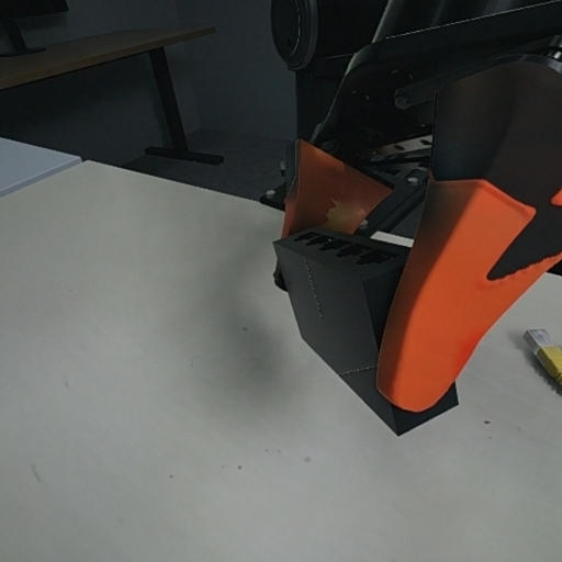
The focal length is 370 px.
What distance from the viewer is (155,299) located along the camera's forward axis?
0.277m

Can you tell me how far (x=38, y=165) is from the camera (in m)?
0.500

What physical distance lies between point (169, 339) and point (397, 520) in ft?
0.535

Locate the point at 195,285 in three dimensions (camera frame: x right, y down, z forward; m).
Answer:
(-0.065, 0.004, 0.285)

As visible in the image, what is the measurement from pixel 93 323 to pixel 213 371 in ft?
0.338

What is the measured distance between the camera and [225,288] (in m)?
0.280

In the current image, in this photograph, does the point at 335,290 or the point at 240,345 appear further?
the point at 240,345

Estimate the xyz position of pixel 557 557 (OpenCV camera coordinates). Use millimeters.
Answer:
(105, 105, 142)

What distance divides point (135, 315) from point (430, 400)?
0.718ft

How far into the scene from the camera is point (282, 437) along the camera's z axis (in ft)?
0.614

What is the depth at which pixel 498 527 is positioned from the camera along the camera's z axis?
0.495ft

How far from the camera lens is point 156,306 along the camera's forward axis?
0.270 meters

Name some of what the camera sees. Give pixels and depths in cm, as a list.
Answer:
- black network box (318, 260): 12.5 cm
- yellow cord (534, 339): 21.0 cm

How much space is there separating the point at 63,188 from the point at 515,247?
0.491m

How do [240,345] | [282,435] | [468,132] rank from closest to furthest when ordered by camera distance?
[468,132], [282,435], [240,345]

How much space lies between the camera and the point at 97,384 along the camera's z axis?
22.1 cm

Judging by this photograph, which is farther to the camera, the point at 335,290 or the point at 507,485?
the point at 507,485

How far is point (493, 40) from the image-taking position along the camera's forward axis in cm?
9.0
